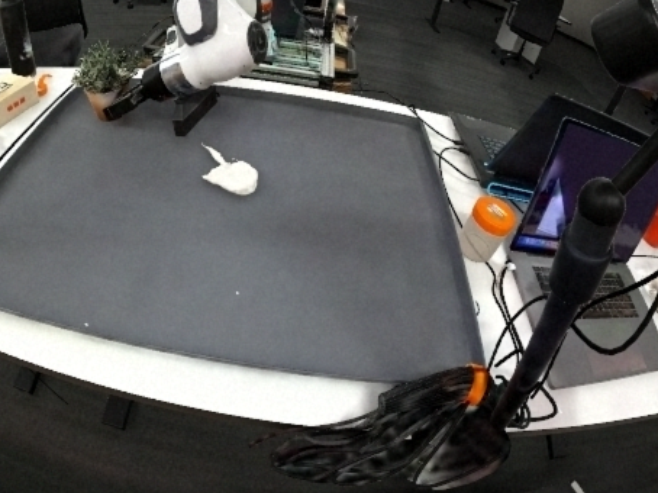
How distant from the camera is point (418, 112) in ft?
3.010

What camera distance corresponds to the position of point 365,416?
0.401m

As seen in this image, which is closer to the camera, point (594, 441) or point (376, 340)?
point (376, 340)

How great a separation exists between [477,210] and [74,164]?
677 millimetres

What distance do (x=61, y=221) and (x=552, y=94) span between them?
0.778 m

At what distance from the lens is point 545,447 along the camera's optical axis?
117.6 centimetres

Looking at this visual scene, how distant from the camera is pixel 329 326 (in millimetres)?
486

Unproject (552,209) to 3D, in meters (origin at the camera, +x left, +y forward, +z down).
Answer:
(-0.380, 0.590, -0.058)

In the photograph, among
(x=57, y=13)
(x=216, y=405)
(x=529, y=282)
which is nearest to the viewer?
(x=216, y=405)

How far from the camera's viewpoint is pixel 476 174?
2.522 ft

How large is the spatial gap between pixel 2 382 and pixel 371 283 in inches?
49.03

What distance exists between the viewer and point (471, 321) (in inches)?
20.30

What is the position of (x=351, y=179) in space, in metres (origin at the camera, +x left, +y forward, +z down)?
(-0.040, 0.685, -0.118)

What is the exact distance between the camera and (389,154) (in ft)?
2.494

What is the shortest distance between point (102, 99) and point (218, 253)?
1.341 ft

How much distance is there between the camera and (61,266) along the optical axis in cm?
45.0

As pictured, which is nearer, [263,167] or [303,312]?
[303,312]
